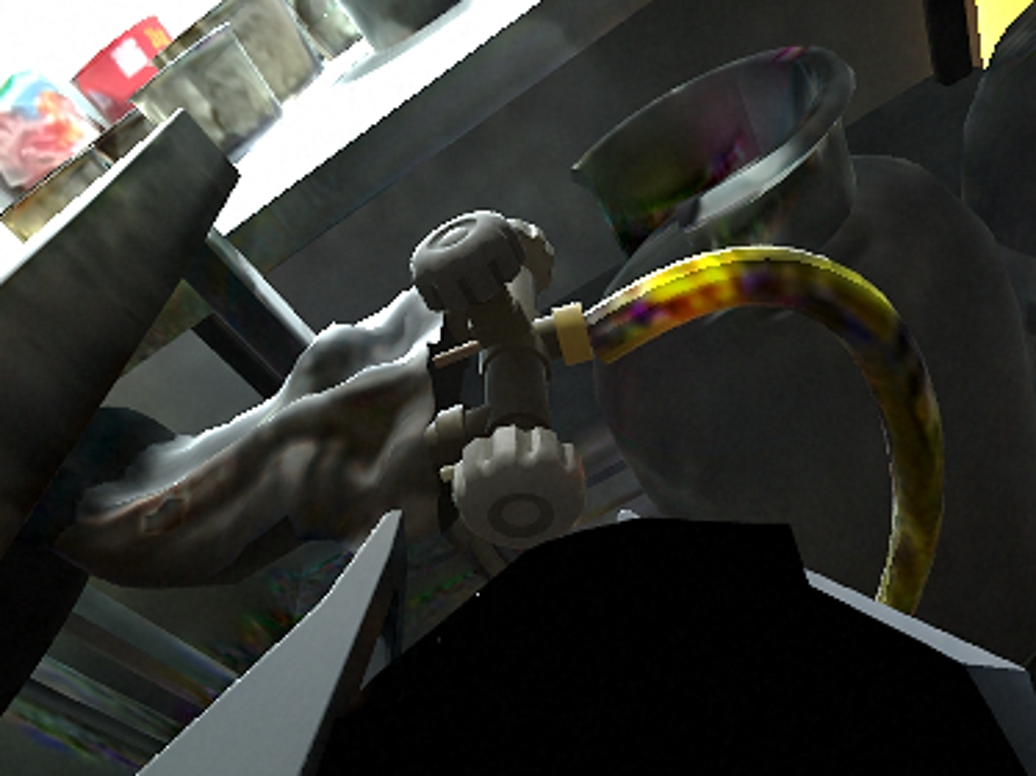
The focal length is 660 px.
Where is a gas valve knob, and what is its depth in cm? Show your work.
Pixel: (533, 483)
Opposite edges: (454, 487), (586, 487)
Size in the image = 586 - 454 = 132 px
Actual size ≈ 2.8 cm
Depth = focal length × actual size / size in the image = 660 × 2.8 / 132 = 14.0 cm
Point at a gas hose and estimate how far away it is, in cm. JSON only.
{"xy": [746, 275], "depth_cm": 16.7}
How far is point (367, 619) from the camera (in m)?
0.098
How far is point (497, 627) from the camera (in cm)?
2.0
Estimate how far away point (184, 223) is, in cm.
31.2
